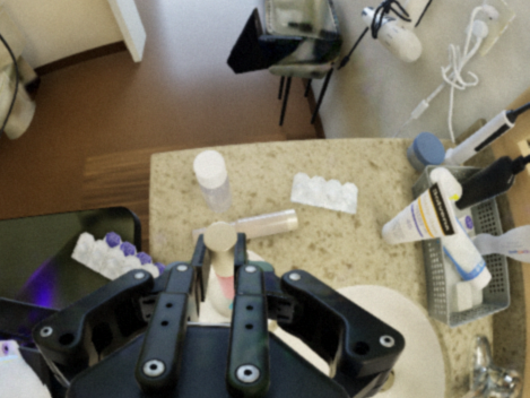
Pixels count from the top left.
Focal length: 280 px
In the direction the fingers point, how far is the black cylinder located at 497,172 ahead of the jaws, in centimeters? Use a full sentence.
Along the gripper's pointing direction, the black cylinder located at 497,172 lies ahead of the fingertips by 12.6 centimeters.
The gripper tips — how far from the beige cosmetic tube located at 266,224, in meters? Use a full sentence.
The gap between the jaw tips and the beige cosmetic tube located at 266,224 is about 0.191 meters.
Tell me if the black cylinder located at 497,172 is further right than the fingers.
Yes.
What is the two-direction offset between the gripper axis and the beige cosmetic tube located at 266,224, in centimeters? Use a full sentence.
To center the beige cosmetic tube located at 266,224 on the tool axis, the gripper moves 4.3 centimeters to the right and 6.2 centimeters down.
